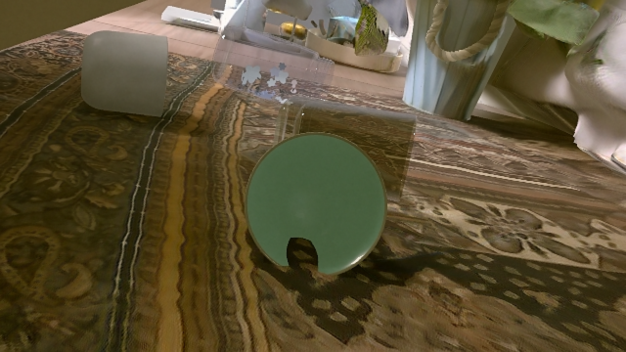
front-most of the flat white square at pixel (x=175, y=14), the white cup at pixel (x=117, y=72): white cup
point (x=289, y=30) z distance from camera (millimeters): 1182
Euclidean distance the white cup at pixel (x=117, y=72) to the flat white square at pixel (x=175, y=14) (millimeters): 645
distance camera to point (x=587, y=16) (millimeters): 712
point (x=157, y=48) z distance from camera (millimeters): 517
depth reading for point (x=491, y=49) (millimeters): 820
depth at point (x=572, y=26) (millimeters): 699
